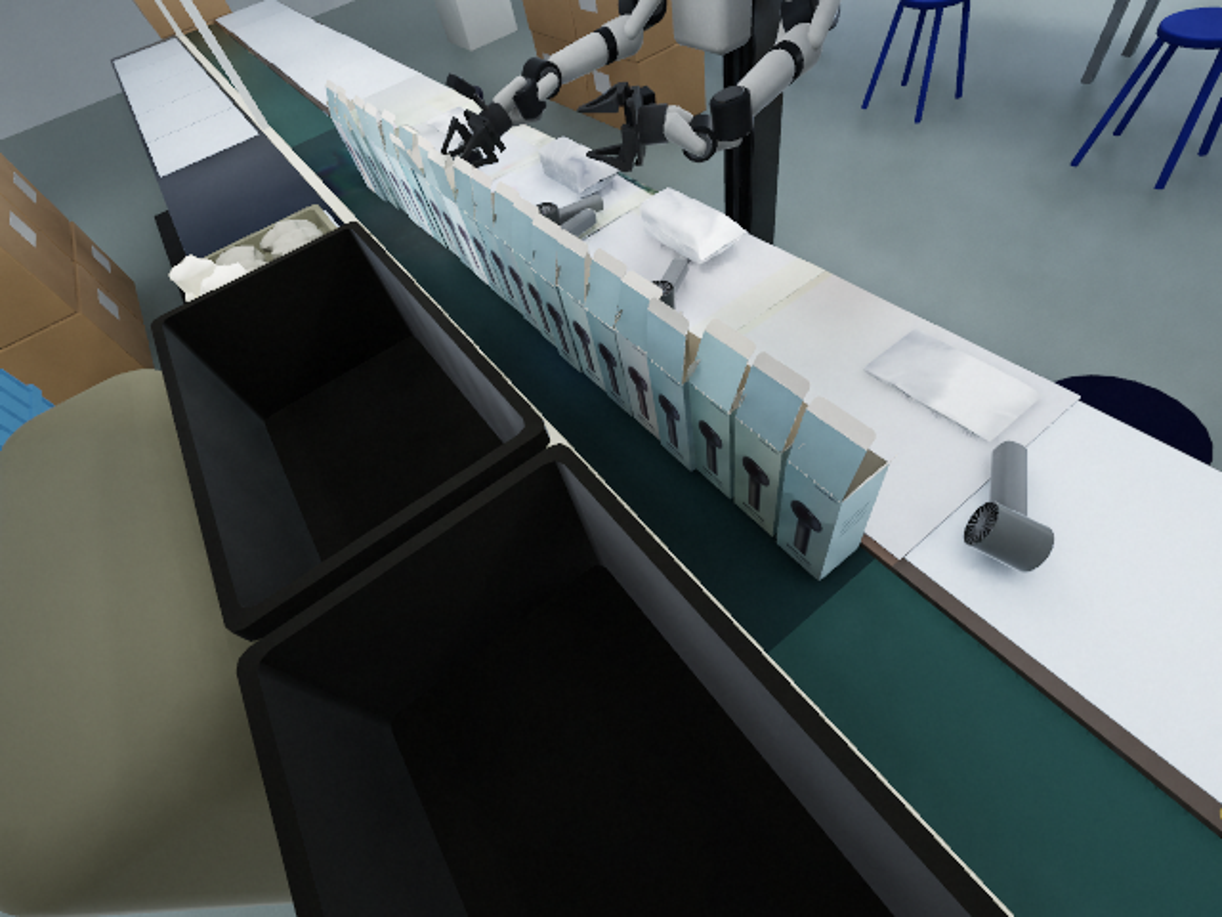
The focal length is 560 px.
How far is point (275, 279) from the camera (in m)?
0.859
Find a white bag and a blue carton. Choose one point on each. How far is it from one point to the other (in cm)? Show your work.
White bag: at (963, 400), depth ~ 74.5 cm
Blue carton: at (468, 214), depth ~ 97.3 cm
Offset in the image plane ~ 80.0 cm
Depth offset = 97.3 - 74.5 = 22.8 cm
Straight-line distance = sqrt(offset in the image plane**2 + depth offset**2) = sqrt(80.0**2 + 22.8**2) = 83.2 cm
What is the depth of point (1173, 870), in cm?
46.3
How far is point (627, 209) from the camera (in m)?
1.200
